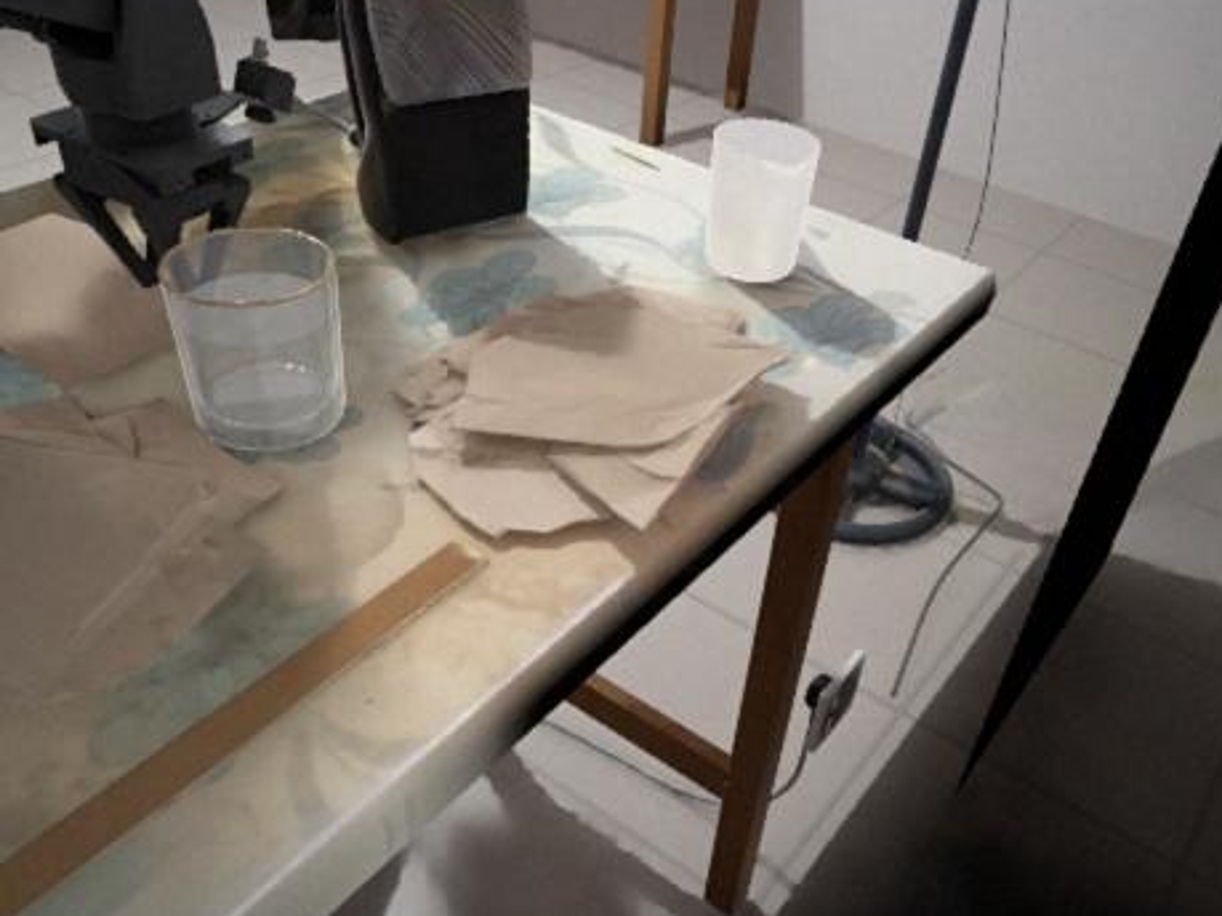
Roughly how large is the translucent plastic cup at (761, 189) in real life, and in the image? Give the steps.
Actual span ≈ 11.9 cm
Opposite edges: (752, 281), (769, 120)
Apparent span = sqrt((769 - 752)^2 + (281 - 120)^2) = 162 px
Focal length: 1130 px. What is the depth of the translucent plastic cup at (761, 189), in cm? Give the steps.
Distance from the camera = focal length * actual span / apparent span = 1130 * 11.9 / 162 = 83.0 cm
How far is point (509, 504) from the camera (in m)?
0.597
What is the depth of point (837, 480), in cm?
92.1
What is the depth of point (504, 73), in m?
0.795
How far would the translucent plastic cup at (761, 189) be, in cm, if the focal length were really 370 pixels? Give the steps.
Distance from the camera = focal length * actual span / apparent span = 370 * 11.9 / 162 = 27.2 cm
